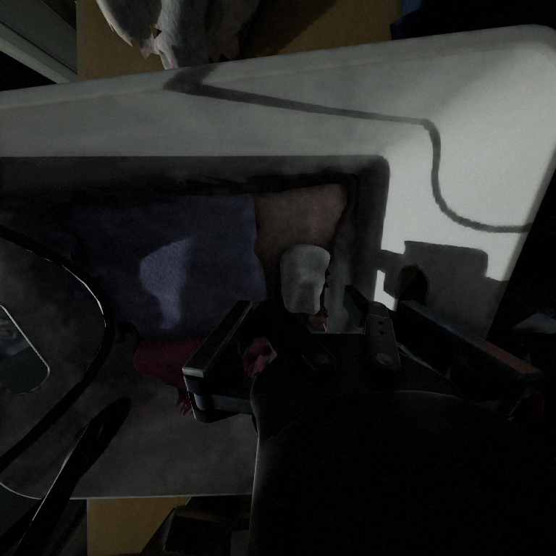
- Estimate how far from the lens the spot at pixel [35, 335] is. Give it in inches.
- 7.2 in
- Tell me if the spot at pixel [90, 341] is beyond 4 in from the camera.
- yes
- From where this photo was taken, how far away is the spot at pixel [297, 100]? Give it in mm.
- 70 mm
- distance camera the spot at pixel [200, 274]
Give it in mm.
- 184 mm
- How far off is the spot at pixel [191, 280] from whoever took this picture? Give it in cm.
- 18.6 cm
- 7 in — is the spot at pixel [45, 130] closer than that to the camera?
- yes
